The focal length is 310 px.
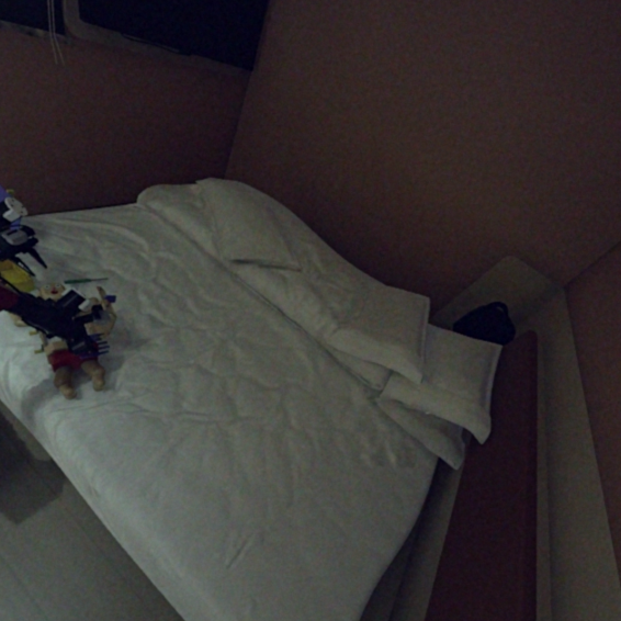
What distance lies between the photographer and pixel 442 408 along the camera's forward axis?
128.7 centimetres

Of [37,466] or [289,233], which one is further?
[289,233]

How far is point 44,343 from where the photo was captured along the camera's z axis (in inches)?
40.26

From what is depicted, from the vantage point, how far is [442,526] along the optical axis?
47.29 inches

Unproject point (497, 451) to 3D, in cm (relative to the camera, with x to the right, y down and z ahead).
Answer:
(69.8, 52.5, 112.7)

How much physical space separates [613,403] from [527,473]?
1.408 ft

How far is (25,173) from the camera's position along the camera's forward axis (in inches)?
78.80

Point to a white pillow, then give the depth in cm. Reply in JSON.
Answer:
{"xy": [443, 383], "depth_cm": 138.5}

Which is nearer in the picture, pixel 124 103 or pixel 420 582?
pixel 420 582

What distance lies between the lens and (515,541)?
2.558 ft

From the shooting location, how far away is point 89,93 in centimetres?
198.4

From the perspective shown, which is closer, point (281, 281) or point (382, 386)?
point (382, 386)

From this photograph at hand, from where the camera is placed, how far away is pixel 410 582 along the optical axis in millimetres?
1119

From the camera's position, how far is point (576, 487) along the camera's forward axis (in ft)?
2.988

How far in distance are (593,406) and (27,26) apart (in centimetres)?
301.7

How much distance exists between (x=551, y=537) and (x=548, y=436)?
42.7 centimetres

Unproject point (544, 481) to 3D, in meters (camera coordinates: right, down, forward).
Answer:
(0.783, 0.569, 1.001)

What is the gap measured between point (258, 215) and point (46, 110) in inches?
53.06
